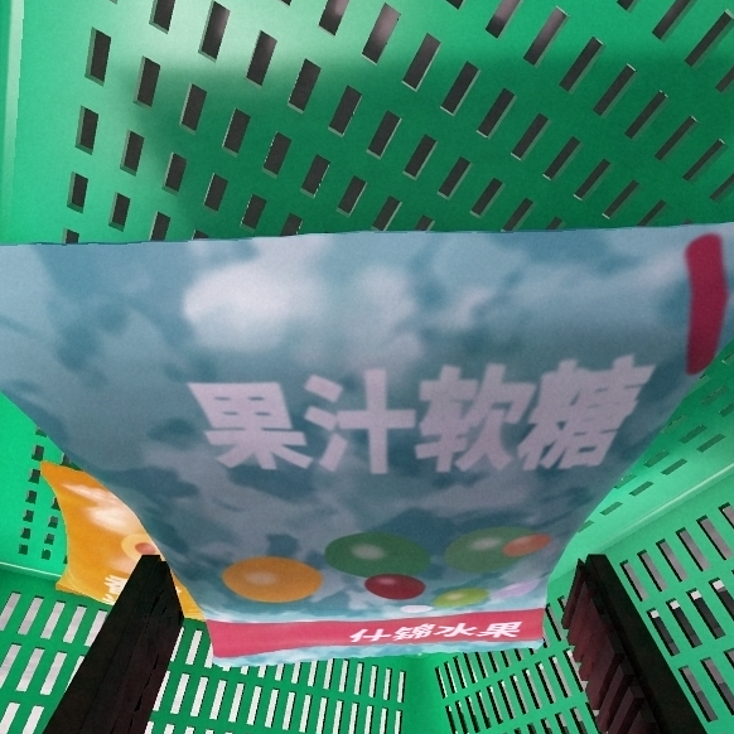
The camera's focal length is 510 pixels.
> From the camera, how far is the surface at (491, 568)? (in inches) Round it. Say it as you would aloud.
four inches
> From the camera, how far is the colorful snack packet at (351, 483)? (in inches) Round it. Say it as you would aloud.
three inches
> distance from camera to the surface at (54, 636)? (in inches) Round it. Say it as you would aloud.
seven inches
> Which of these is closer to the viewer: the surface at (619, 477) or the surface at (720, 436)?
the surface at (619, 477)
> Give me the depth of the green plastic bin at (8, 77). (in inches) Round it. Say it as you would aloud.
three inches
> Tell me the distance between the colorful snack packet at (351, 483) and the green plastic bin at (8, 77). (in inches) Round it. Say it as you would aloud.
three inches
